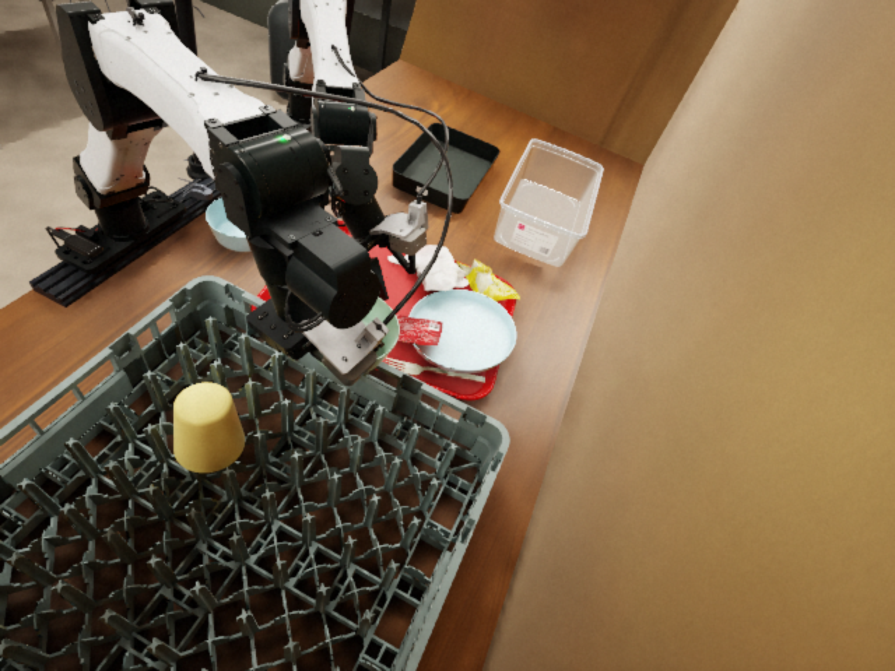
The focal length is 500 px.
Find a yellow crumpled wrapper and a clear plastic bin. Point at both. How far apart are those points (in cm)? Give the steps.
Yellow crumpled wrapper: at (488, 288), depth ~ 91.9 cm
Clear plastic bin: at (539, 197), depth ~ 119.8 cm
Offset in the image plane ~ 28.5 cm
Depth offset = 119.8 - 91.9 = 27.9 cm
Total distance = sqrt(offset in the image plane**2 + depth offset**2) = sqrt(28.5**2 + 27.9**2) = 39.9 cm
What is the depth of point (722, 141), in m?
0.641
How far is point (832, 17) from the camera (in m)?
0.454
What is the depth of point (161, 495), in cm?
53.4
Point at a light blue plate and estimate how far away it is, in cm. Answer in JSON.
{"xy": [463, 336], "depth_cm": 85.1}
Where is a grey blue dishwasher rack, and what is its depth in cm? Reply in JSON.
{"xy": [58, 442], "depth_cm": 57.6}
